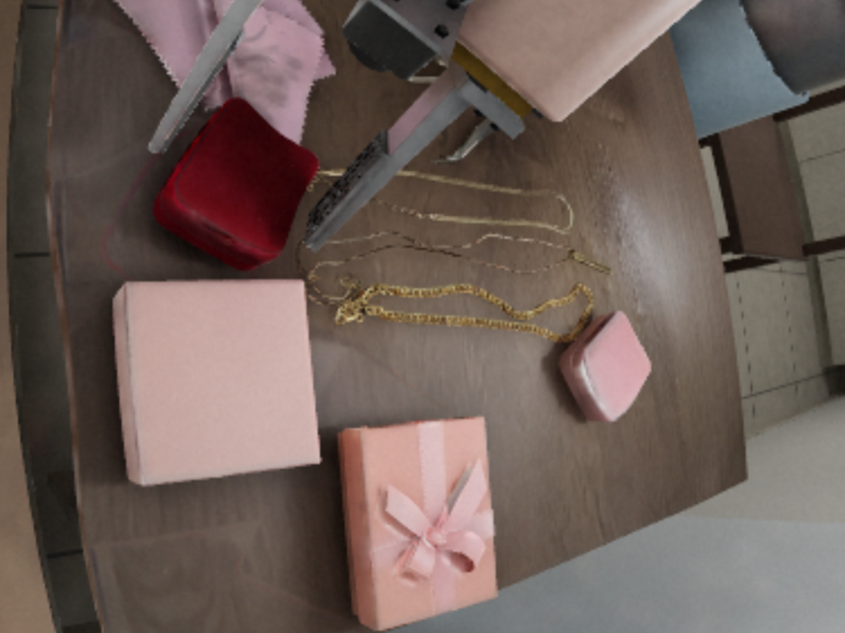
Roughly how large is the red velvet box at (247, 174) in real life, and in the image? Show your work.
Actual size ≈ 6.0 cm
Edge pixels: (202, 251), (276, 128)
Size in the image = √((276 − 202)² + (251 − 128)²) = 144 px
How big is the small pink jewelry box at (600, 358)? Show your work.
Actual size ≈ 5.6 cm
Edge pixels: (584, 329), (628, 408)
Size in the image = √((628 − 584)² + (408 − 329)²) = 90 px
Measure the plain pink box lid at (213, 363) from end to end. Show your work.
Actual size ≈ 7.2 cm
Edge pixels: (206, 282), (224, 475)
Size in the image = √((224 − 206)² + (475 − 282)²) = 194 px
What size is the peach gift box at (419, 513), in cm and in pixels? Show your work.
Actual size ≈ 9.1 cm
Edge pixels: (412, 421), (429, 617)
Size in the image = √((429 − 412)² + (617 − 421)²) = 197 px
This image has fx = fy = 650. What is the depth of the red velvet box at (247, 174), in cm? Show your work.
Depth = focal length × actual size ÷ size in the image = 650 × 6.0 ÷ 144 = 27.1 cm
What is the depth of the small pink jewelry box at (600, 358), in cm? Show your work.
Depth = focal length × actual size ÷ size in the image = 650 × 5.6 ÷ 90 = 40.4 cm
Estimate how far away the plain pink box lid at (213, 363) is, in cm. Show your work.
Depth = focal length × actual size ÷ size in the image = 650 × 7.2 ÷ 194 = 24.1 cm
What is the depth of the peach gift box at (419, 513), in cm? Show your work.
Depth = focal length × actual size ÷ size in the image = 650 × 9.1 ÷ 197 = 30.0 cm
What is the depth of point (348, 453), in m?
0.282
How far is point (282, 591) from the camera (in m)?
0.272
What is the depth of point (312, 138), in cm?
30.0
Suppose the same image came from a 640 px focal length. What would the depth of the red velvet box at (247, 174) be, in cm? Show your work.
Depth = focal length × actual size ÷ size in the image = 640 × 6.0 ÷ 144 = 26.7 cm
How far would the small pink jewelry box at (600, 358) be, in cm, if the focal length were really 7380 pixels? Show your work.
Depth = focal length × actual size ÷ size in the image = 7380 × 5.6 ÷ 90 = 459.2 cm
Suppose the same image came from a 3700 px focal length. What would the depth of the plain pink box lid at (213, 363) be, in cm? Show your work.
Depth = focal length × actual size ÷ size in the image = 3700 × 7.2 ÷ 194 = 137.3 cm
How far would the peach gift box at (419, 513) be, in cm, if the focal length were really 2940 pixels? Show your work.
Depth = focal length × actual size ÷ size in the image = 2940 × 9.1 ÷ 197 = 135.8 cm
